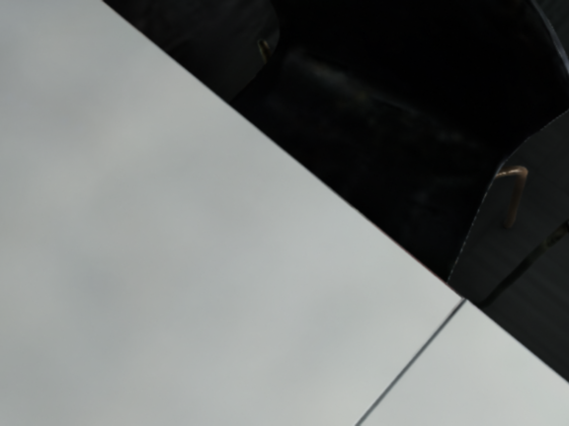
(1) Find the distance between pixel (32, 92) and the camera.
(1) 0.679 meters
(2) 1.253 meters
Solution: 2
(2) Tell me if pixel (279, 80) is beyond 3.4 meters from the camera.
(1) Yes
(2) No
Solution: 2
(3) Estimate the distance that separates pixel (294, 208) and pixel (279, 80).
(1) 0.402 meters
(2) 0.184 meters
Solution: 1
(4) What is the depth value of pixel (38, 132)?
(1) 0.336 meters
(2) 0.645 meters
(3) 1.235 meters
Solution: 3
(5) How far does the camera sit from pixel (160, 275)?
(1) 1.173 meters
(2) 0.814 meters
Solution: 1
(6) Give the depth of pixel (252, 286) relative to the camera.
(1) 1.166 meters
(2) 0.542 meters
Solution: 1
